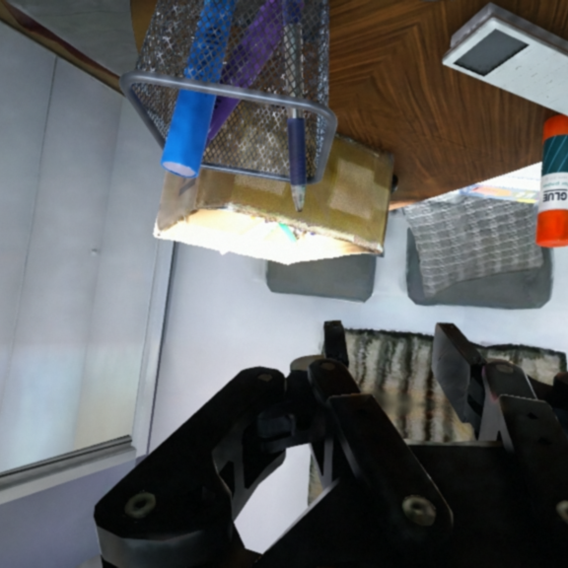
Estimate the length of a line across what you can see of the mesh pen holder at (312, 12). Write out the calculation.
True size ~ 10.5 cm
Edge pixels: (123, 92), (328, 92)
Size in pixels = 328 - 123 = 205 px
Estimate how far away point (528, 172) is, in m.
0.945
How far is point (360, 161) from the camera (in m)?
0.421
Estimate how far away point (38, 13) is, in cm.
95.6
